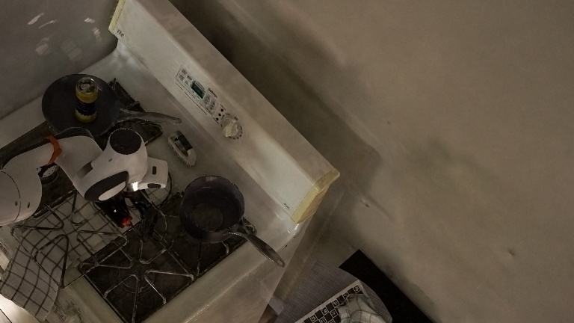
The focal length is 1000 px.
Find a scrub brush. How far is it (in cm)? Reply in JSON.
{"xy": [184, 147], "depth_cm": 270.8}
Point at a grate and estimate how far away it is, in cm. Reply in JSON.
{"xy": [47, 228], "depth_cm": 251.0}
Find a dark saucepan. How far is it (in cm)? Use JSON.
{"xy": [232, 213], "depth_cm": 266.4}
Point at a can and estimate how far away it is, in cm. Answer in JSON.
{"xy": [84, 87], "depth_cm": 259.2}
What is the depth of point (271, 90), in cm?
280.1
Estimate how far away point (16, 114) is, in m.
2.70
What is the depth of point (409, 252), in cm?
275.8
